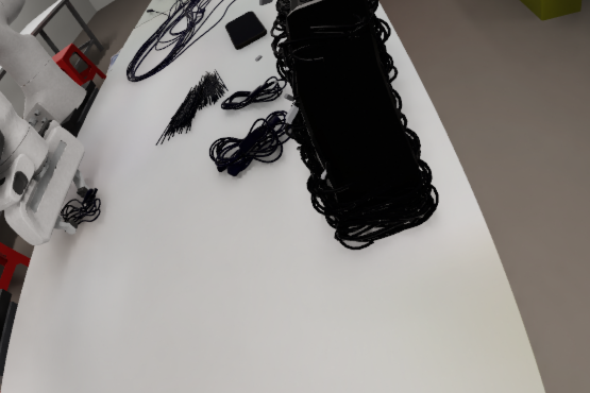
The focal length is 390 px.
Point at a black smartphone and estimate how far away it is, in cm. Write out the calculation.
Location: (255, 30)
Endpoints: (230, 38), (260, 21)
Size in pixels = √((260 − 230)² + (38 − 21)²) = 34 px
Actual size ≈ 7.0 cm
Depth = focal length × actual size ÷ size in pixels = 390 × 7.0 ÷ 34 = 80.3 cm
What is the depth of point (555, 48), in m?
1.487
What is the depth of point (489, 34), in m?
1.679
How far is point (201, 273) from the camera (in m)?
0.427
